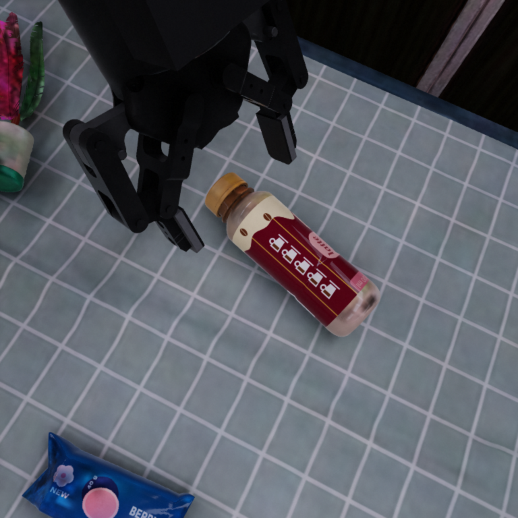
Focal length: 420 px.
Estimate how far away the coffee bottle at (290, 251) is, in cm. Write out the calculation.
Physical span ≈ 15.5 cm
Endpoints: (229, 194), (364, 319)
Apparent span = √((364 − 229)² + (319 − 194)²) = 184 px
Distance = focal length × physical span / apparent span = 420 × 15.5 / 184 = 35.4 cm
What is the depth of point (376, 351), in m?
0.38
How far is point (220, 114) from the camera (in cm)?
23.4
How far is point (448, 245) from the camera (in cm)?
41.8
